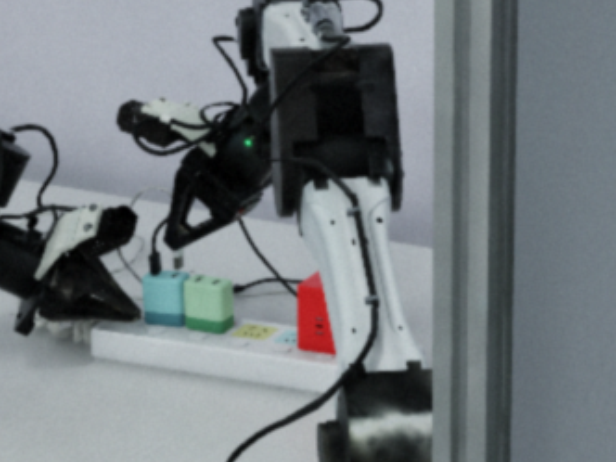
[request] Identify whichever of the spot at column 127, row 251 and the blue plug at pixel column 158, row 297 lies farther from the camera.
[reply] I think the spot at column 127, row 251.
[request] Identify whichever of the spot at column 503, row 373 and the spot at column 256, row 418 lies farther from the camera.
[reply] I think the spot at column 256, row 418.
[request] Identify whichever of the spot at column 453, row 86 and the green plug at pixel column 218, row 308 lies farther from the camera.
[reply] I think the green plug at pixel column 218, row 308.
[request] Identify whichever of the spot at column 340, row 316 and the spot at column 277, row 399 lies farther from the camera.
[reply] I think the spot at column 277, row 399.
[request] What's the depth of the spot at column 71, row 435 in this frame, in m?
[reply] Roughly 1.85 meters.
